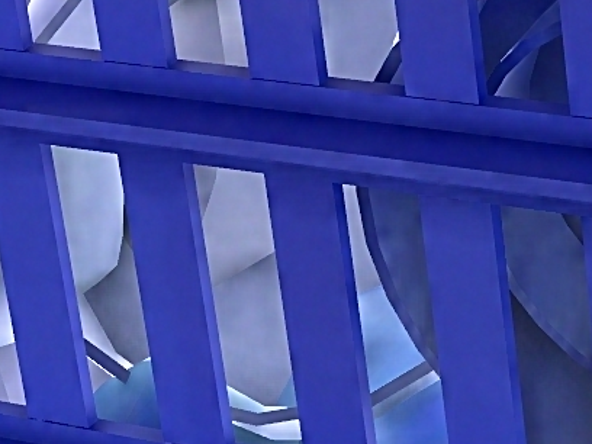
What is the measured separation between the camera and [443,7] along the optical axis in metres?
0.540

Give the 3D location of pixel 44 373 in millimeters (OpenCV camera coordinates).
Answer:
(-44, 27, 618)

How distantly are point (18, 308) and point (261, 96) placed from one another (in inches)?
2.94

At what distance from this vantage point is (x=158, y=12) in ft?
1.864

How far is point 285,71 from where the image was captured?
561 millimetres

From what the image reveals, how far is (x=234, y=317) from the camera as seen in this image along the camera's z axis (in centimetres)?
67.9

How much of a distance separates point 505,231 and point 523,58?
40 mm

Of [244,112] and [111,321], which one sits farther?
[111,321]

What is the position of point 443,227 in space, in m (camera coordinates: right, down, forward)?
(0.023, 0.001, 0.559)

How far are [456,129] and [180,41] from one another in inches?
6.02

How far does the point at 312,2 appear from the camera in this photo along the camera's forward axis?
0.553m

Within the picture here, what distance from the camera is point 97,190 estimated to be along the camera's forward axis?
26.68 inches

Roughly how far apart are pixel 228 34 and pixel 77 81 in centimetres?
10.9

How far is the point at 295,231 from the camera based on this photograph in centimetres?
57.4

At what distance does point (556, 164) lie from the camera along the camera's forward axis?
53.3 centimetres

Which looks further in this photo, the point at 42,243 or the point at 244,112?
the point at 42,243
